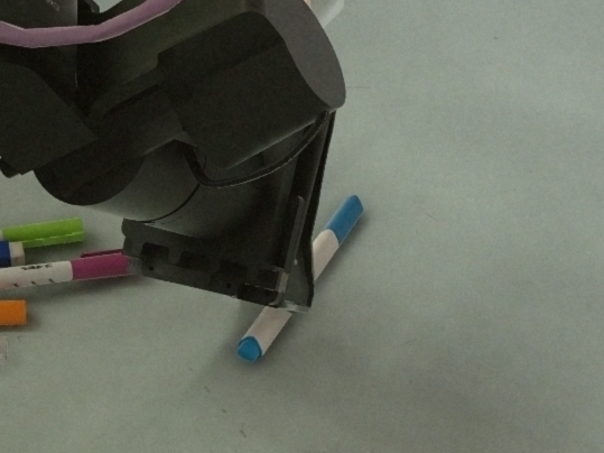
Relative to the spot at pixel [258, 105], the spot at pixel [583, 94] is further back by 35.1 centimeters.
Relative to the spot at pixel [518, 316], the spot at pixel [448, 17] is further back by 17.3 centimeters.
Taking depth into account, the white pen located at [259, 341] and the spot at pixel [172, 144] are 18.1 centimeters apart.
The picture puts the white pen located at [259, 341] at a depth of 90.1 centimeters.
